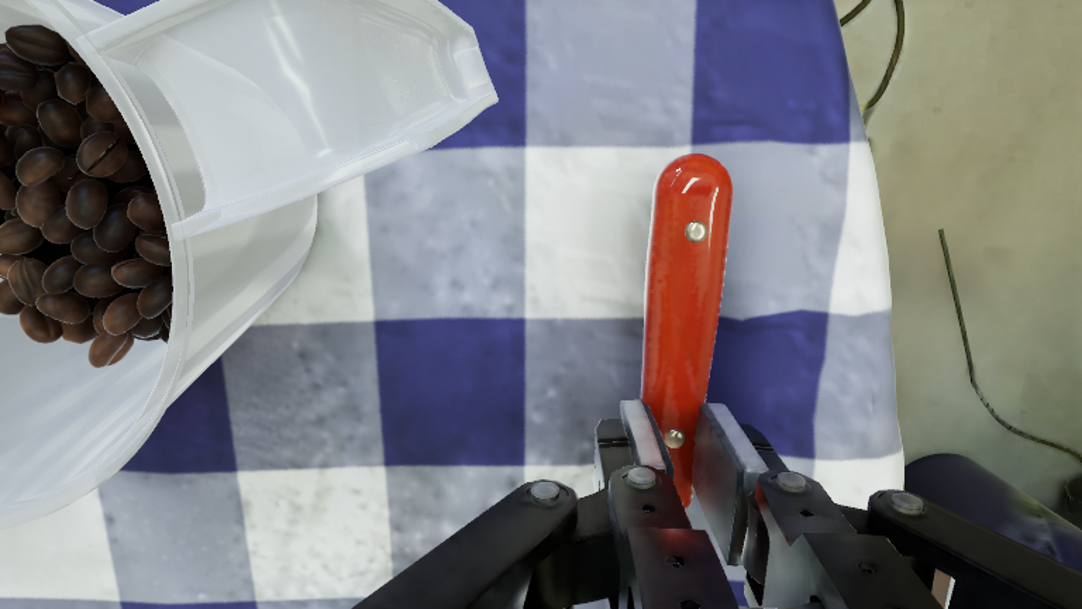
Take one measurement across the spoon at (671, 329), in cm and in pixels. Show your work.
True span ≈ 1.7 cm
Edges: (644, 326), (715, 334)
Span in the image = √((715 - 644)² + (334 - 326)²) = 71 px
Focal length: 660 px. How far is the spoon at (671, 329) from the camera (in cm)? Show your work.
Distance = focal length × true span / span in the image = 660 × 1.7 / 71 = 15.8 cm
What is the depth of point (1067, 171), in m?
0.909
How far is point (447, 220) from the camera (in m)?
0.168
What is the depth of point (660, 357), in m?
0.154
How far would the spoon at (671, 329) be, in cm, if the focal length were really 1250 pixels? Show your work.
Distance = focal length × true span / span in the image = 1250 × 1.7 / 71 = 29.9 cm
